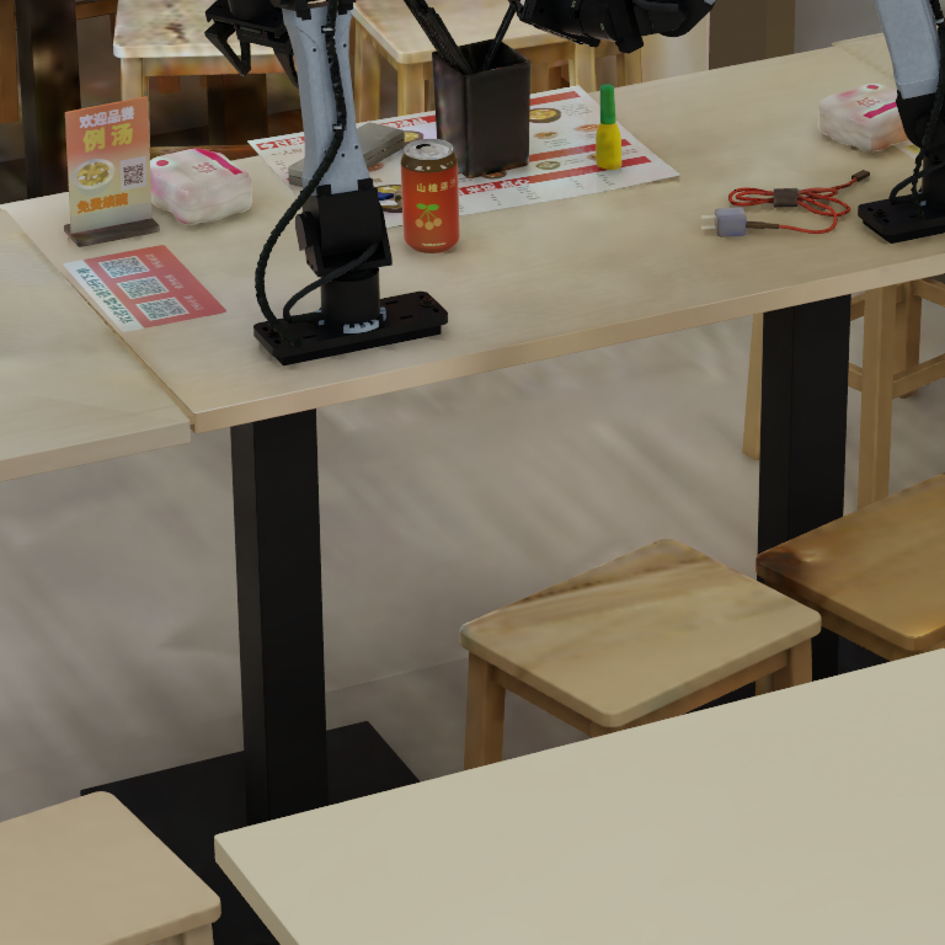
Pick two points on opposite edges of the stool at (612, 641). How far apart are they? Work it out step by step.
Physical size ≈ 35.9 cm
Opposite edges: (467, 679), (788, 597)
Apparent size = √((788 − 467)² + (679 − 597)²) = 331 px
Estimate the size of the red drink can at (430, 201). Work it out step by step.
Physical size ≈ 12.6 cm
Opposite edges: (428, 139), (432, 253)
Apparent size = √((432 − 428)² + (253 − 139)²) = 114 px
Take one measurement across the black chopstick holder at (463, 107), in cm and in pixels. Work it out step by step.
Physical size ≈ 15.7 cm
Opposite edges: (479, 41), (487, 174)
Apparent size = √((487 − 479)² + (174 − 41)²) = 133 px
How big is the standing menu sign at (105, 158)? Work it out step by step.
Physical size ≈ 15.4 cm
Opposite edges: (100, 105), (113, 240)
Apparent size = √((113 − 100)² + (240 − 105)²) = 136 px
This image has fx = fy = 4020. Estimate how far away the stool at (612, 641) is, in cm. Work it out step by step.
Distance from the camera = focal length × physical size ÷ apparent size = 4020 × 35.9 ÷ 331 = 436.0 cm
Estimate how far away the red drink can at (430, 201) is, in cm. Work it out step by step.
Distance from the camera = focal length × physical size ÷ apparent size = 4020 × 12.6 ÷ 114 = 444.3 cm
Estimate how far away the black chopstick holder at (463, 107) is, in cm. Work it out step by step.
Distance from the camera = focal length × physical size ÷ apparent size = 4020 × 15.7 ÷ 133 = 474.5 cm
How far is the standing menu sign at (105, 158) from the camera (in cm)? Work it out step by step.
Distance from the camera = focal length × physical size ÷ apparent size = 4020 × 15.4 ÷ 136 = 455.2 cm
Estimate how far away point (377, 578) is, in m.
5.327
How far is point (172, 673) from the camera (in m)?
5.120
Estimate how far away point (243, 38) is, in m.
4.447
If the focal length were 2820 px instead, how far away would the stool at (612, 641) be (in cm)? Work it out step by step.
Distance from the camera = focal length × physical size ÷ apparent size = 2820 × 35.9 ÷ 331 = 305.9 cm
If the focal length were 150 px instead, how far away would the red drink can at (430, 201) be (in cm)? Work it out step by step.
Distance from the camera = focal length × physical size ÷ apparent size = 150 × 12.6 ÷ 114 = 16.6 cm
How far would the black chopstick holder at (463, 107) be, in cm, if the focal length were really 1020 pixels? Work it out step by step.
Distance from the camera = focal length × physical size ÷ apparent size = 1020 × 15.7 ÷ 133 = 120.4 cm
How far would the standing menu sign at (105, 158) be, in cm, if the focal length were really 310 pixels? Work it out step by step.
Distance from the camera = focal length × physical size ÷ apparent size = 310 × 15.4 ÷ 136 = 35.1 cm
